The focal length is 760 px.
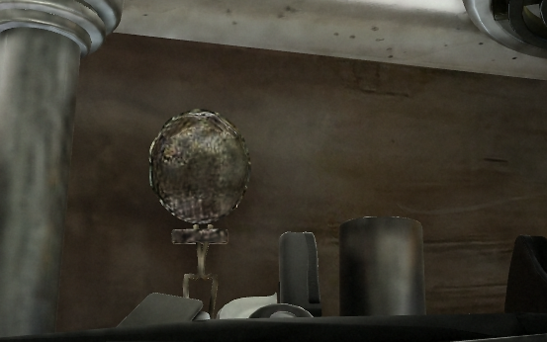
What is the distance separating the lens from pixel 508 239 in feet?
1.105

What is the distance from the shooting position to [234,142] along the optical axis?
266mm

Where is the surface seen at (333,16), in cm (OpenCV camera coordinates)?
(2.5, -6.4, 31.5)

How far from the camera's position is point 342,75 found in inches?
13.68

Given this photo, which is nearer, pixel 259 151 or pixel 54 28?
pixel 54 28

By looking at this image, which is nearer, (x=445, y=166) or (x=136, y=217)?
(x=136, y=217)

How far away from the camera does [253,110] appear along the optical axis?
334 mm

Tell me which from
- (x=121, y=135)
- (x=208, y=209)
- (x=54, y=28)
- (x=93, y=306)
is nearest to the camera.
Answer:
(x=54, y=28)

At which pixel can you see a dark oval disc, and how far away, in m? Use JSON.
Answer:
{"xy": [219, 165], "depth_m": 0.270}

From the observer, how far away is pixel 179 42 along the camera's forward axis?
0.338 m

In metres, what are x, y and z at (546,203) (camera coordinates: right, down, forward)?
(0.126, 0.015, 0.346)

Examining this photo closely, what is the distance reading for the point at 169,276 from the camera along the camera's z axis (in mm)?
305

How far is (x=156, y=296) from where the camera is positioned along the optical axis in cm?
12.3

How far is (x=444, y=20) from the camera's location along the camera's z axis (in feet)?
1.037

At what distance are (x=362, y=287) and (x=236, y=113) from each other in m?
0.182

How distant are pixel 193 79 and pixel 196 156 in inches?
2.85

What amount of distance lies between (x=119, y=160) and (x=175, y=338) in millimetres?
258

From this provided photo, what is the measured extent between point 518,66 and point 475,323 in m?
0.305
